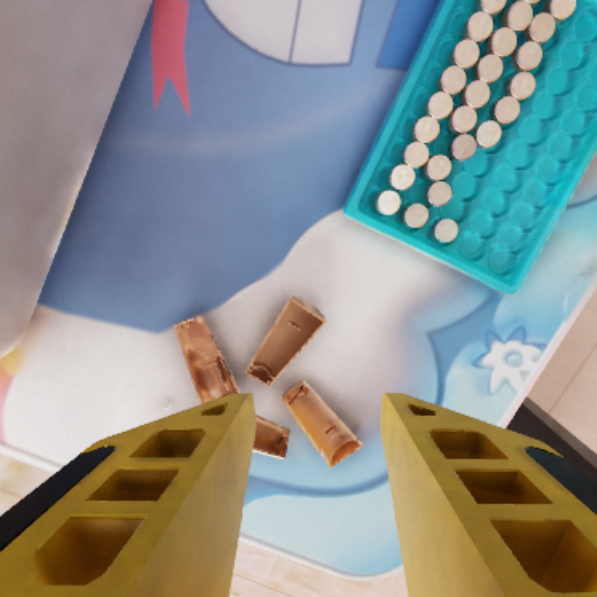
**What distance is pixel (472, 36) from the robot's fingertips? I need it in millimeters. Return JSON.**
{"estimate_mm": 163}

**How far left/right must the TCP travel to sit in line with the casing located at (299, 320)? I need it in millimeters. Return JSON. Use signs: + is right.**
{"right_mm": -10}

**how much further forward from the gripper tips to the casing located at (299, 320)
I need it in millimeters. Return JSON.**
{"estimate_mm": 78}

**Please estimate how far pixel (379, 336) lies ahead of the gripper tips along its pointing axis. I need it in millimeters. Return JSON.**
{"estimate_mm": 79}

**In order to align with pixel (379, 336), should the arm translate left or right? Return JSON.**
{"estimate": "right"}

